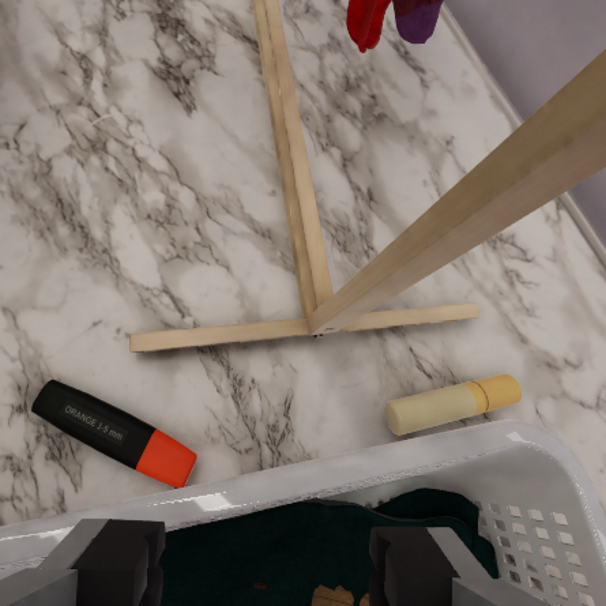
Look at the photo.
depth of the wooden stand @ (x=531, y=170)	0.101 m
range pixel (x=139, y=533) to the wooden stand @ (x=531, y=170)	0.115 m
pixel (x=471, y=383) distance from pixel (x=381, y=46)	0.362 m
farther from viewpoint pixel (x=120, y=328) vs pixel (x=447, y=119)	Pixel (x=447, y=119)
pixel (x=381, y=46) range from camera	0.436 m
depth order pixel (x=139, y=533) vs pixel (x=471, y=383) - farther	Pixel (x=471, y=383)
range to pixel (x=183, y=307)	0.311 m
